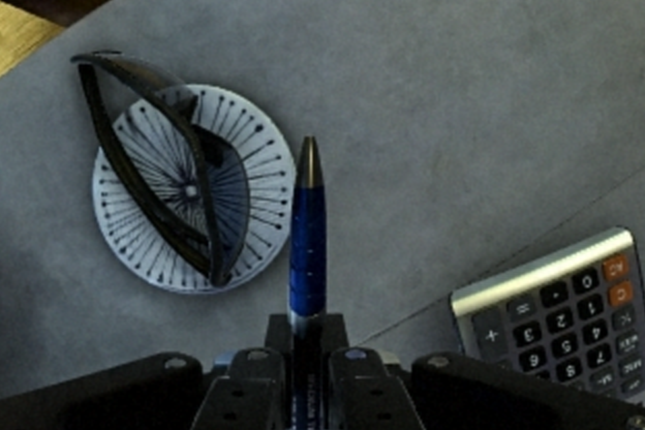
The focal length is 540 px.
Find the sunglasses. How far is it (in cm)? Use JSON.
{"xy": [207, 145], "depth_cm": 23.1}
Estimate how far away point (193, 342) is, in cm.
27.2
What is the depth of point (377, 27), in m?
0.263
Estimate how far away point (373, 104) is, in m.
0.266
